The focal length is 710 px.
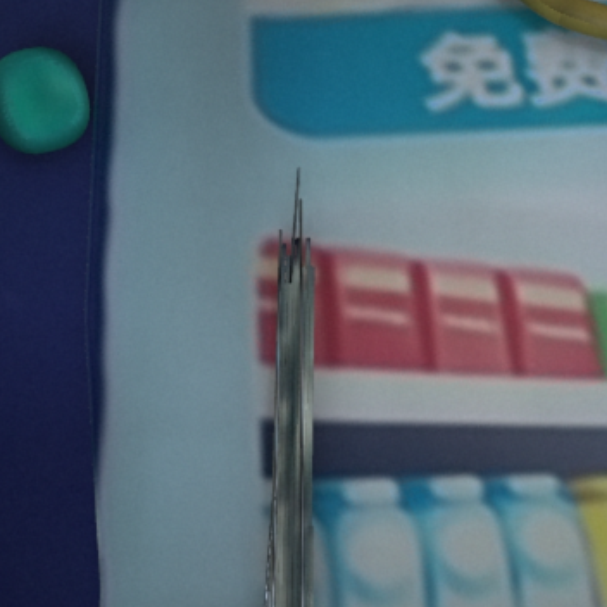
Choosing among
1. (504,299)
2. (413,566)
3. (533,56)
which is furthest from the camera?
(533,56)

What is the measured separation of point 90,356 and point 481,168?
0.356 feet

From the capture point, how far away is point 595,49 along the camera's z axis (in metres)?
0.196

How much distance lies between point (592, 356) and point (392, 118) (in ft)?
0.262

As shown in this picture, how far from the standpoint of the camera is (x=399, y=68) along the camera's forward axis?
196 mm

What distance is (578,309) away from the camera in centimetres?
17.0

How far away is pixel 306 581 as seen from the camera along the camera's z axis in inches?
5.74

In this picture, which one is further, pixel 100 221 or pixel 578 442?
pixel 100 221

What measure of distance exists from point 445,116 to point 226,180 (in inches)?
2.37

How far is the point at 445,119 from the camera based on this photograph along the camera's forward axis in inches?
7.48

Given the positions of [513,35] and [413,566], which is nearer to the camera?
[413,566]

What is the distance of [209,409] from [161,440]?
13mm

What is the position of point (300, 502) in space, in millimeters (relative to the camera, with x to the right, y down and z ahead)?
(-1, 43, 151)

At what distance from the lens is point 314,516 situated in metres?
0.155

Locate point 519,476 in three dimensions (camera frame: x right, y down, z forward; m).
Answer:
(0.049, 0.039, 0.156)

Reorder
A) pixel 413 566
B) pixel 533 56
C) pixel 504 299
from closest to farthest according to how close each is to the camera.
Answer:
1. pixel 413 566
2. pixel 504 299
3. pixel 533 56

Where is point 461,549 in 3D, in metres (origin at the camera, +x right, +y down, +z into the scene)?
(0.034, 0.054, 0.151)

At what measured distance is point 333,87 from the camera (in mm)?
195

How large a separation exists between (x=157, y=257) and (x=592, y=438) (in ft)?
0.368

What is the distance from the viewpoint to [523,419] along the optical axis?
0.528 feet

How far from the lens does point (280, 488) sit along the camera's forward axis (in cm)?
15.4

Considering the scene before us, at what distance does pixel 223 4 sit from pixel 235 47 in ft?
0.050

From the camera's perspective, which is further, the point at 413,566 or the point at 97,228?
the point at 97,228
